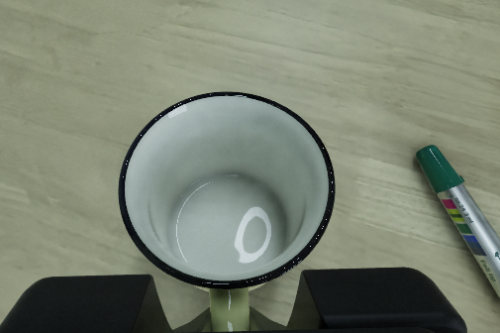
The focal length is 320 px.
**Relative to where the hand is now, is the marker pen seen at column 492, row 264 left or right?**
Right

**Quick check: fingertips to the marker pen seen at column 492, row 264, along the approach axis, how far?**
4.9 cm

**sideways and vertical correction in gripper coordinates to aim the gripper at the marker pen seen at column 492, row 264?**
Right by 17.1 cm, then down by 1.4 cm

